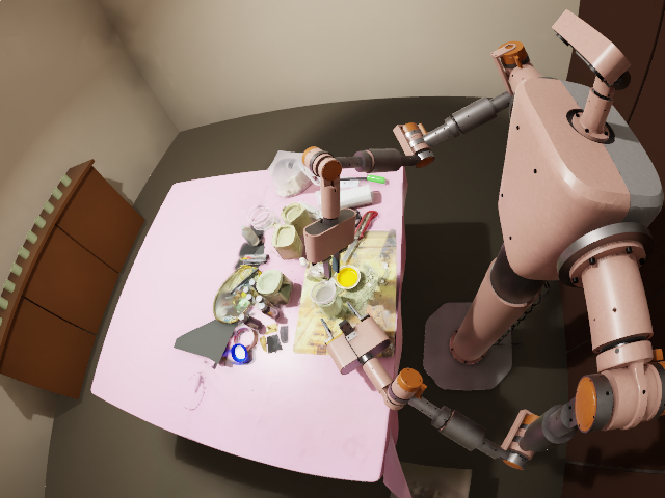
Prompt: The paper towel roll at pixel (x=363, y=191) nearer to the lens than pixel (x=530, y=213)? (Y/N)
Response: N.

Prompt: Which one's further back, the red utility knife at pixel (x=367, y=222) or pixel (x=357, y=354)?
Response: red utility knife at pixel (x=367, y=222)

Prompt: does the camera sit more than 50cm from the pale green cast block at pixel (x=284, y=237)
(Y/N)
Response: Y.

Prompt: Hey, which is nearer the camera, pixel (x=358, y=158) or pixel (x=144, y=350)?
Response: pixel (x=358, y=158)

Prompt: Order pixel (x=611, y=362) and pixel (x=237, y=426) by distance to the camera: which is closest?
Response: pixel (x=611, y=362)

Prompt: please estimate depth for pixel (x=517, y=282)
Report lengths in centimetres. Just the number.
Response: 65

